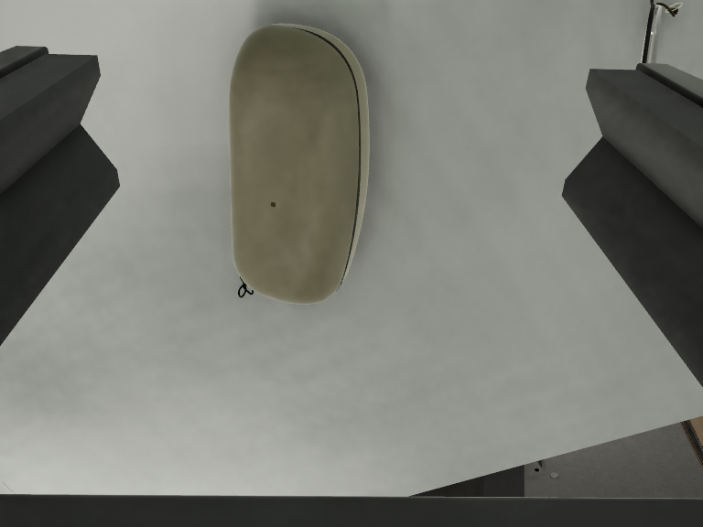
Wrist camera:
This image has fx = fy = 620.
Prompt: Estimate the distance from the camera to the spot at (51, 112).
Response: 7.7 centimeters

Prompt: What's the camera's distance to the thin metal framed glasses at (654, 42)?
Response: 30.5 centimeters

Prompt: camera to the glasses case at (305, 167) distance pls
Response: 31.9 centimeters

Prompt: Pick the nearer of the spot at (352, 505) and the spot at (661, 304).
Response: the spot at (352, 505)

